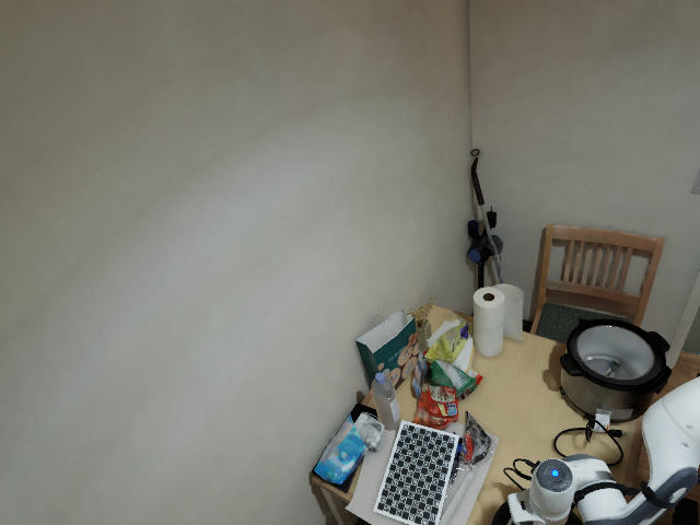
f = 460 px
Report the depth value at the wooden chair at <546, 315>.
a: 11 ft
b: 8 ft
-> b: 8 ft
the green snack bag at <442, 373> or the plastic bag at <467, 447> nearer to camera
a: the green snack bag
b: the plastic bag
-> b: the plastic bag
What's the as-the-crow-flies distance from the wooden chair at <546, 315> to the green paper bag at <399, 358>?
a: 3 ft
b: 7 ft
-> a: 3 ft
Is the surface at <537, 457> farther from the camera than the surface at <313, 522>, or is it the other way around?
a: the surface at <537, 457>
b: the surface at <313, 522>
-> b: the surface at <313, 522>
